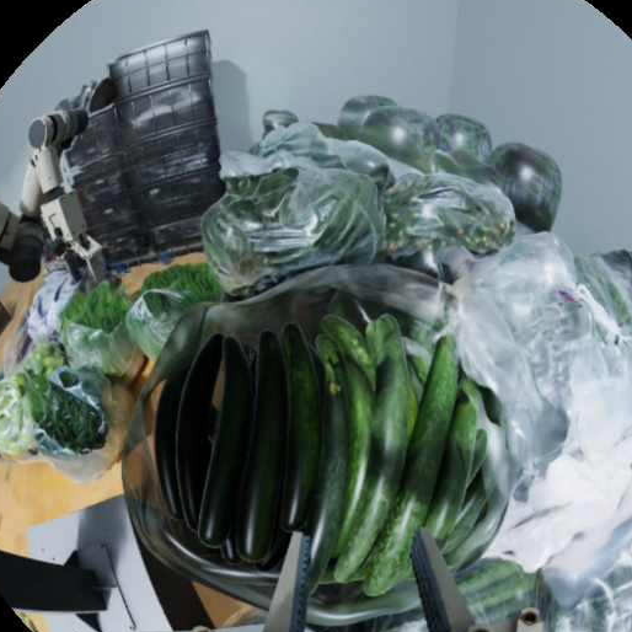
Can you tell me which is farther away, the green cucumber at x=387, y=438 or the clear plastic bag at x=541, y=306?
The clear plastic bag.
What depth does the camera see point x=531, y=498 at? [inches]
9.8 in.
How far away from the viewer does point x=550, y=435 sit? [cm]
23.1 cm.
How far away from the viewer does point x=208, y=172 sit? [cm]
160.0 cm.
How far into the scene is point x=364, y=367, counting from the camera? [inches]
13.0 in.
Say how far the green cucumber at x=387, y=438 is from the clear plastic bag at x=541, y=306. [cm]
28.2 cm.
